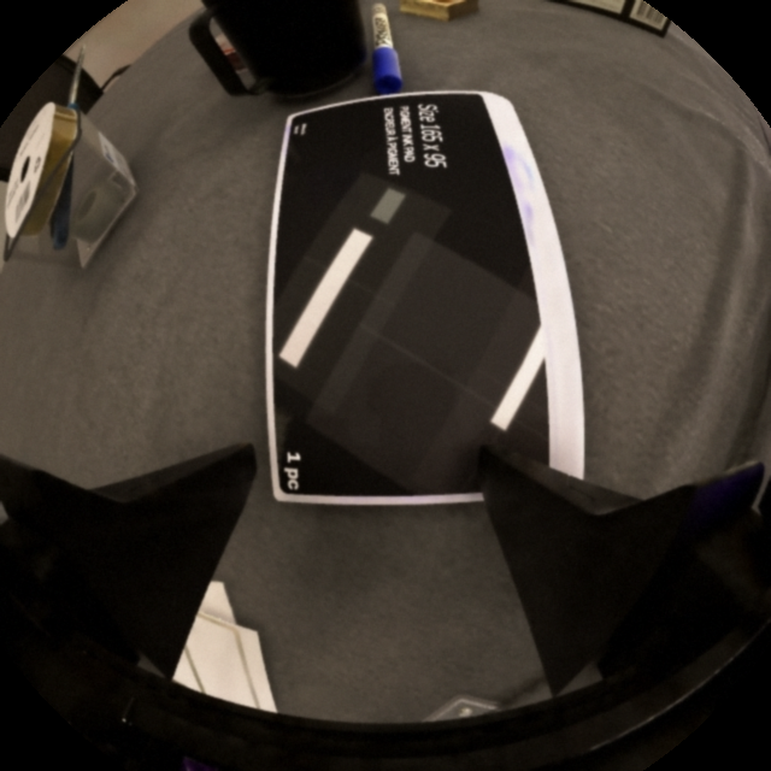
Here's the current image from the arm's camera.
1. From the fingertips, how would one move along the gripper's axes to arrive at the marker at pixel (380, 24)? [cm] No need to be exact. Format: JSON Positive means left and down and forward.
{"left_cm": 0, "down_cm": -28, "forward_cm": 10}
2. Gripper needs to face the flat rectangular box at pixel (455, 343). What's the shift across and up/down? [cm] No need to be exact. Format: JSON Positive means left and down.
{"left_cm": -3, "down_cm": -4}
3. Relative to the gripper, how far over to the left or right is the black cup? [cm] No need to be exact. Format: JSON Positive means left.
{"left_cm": 4}
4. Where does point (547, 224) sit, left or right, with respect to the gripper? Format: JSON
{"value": "right"}
